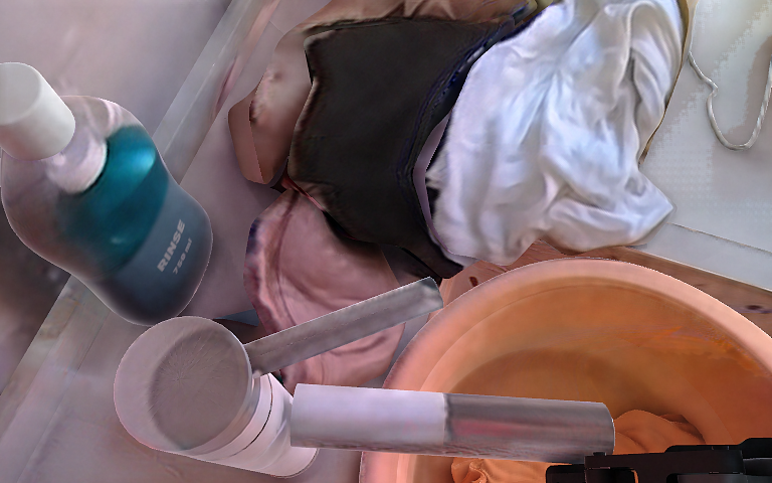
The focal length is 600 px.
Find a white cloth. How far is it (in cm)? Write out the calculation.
Location: (550, 160)
Opposite edges: (550, 3), (550, 247)
Apparent size = 247 - 3 = 244 px
Real size ~ 18.6 cm
Depth = focal length * real size / apparent size = 600 * 18.6 / 244 = 45.7 cm
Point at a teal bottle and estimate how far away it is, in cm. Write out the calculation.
Location: (138, 226)
Opposite edges: (53, 263), (165, 164)
Apparent size = sqrt((165 - 53)**2 + (263 - 164)**2) = 149 px
Real size ~ 8.7 cm
Depth = focal length * real size / apparent size = 600 * 8.7 / 149 = 35.0 cm
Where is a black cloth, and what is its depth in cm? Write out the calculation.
Location: (377, 79)
Opposite edges: (372, 242), (405, 21)
Apparent size = sqrt((405 - 372)**2 + (242 - 21)**2) = 223 px
Real size ~ 16.0 cm
Depth = focal length * real size / apparent size = 600 * 16.0 / 223 = 43.0 cm
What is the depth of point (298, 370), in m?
0.345
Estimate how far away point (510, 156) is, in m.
0.424
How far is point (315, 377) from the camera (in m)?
0.354
